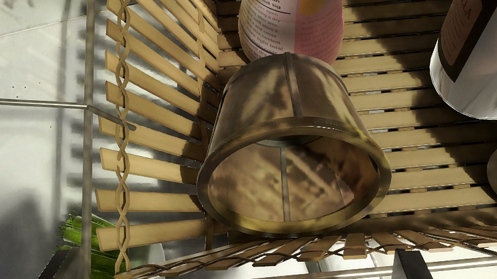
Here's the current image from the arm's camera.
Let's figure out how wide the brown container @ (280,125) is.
Approximately 3.4 in.
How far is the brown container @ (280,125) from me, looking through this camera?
8.6 in from the camera.
